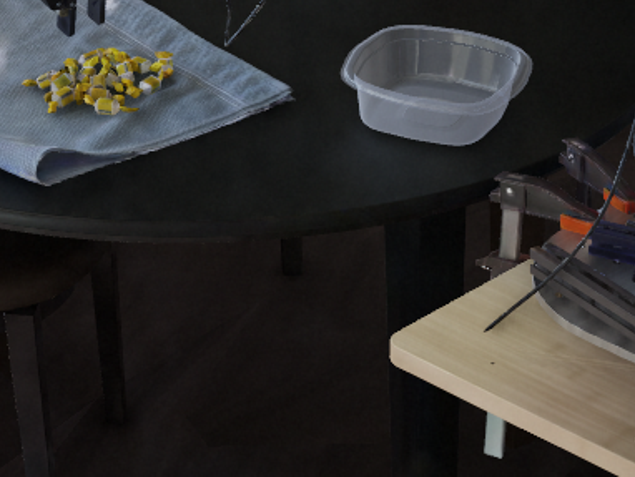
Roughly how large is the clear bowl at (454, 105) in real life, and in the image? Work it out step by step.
Physical size ≈ 17.0 cm
Opposite edges: (340, 68), (513, 97)
Size in the image = √((513 − 340)² + (97 − 68)²) = 175 px
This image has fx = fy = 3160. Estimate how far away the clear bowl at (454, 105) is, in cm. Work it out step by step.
Distance = focal length × physical size / size in the image = 3160 × 17.0 / 175 = 307.0 cm
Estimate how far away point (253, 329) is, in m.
4.205
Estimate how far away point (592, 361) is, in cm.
266.6
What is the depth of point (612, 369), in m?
2.653
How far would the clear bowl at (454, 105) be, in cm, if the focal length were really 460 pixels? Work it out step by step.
Distance = focal length × physical size / size in the image = 460 × 17.0 / 175 = 44.7 cm
